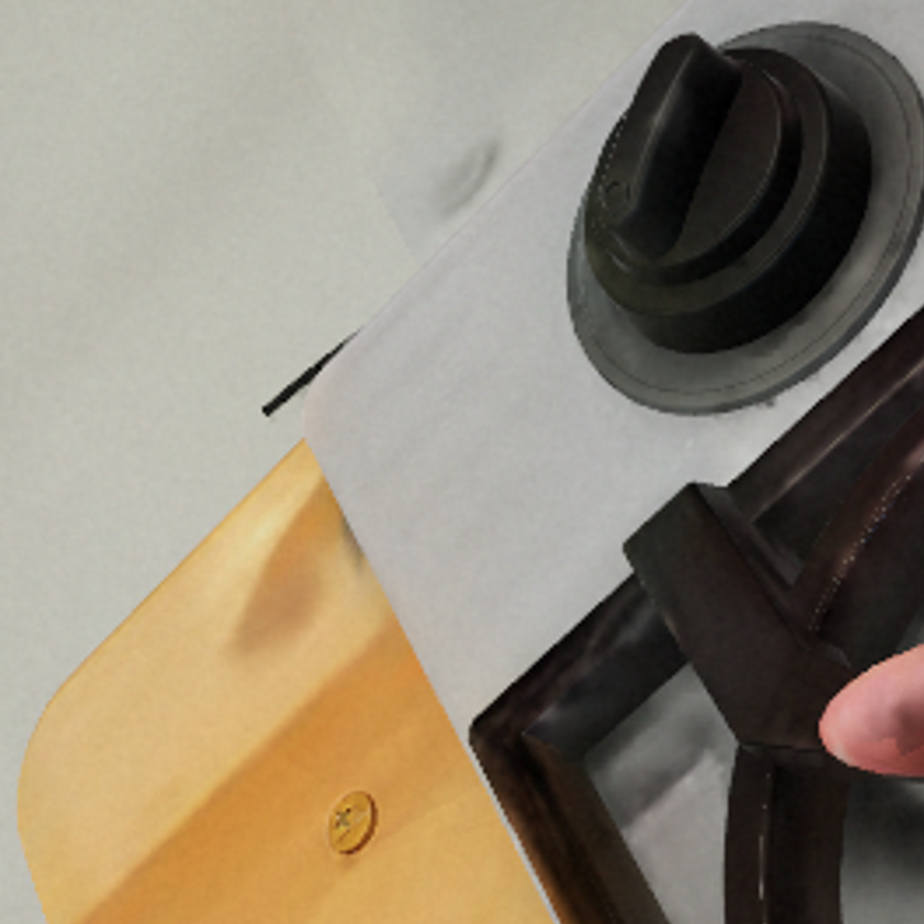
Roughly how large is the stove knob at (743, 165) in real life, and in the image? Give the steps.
Real size ≈ 3.5 cm
Edges: (645, 339), (802, 63)
Apparent size = √((802 - 645)² + (339 - 63)²) = 318 px
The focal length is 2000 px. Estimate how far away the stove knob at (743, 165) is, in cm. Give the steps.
Depth = focal length · real size / apparent size = 2000 · 3.5 / 318 = 22.0 cm
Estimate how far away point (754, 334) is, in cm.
22.9
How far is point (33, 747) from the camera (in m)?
0.31
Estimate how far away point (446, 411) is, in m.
0.26
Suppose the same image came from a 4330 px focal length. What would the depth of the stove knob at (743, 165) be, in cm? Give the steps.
Depth = focal length · real size / apparent size = 4330 · 3.5 / 318 = 47.7 cm
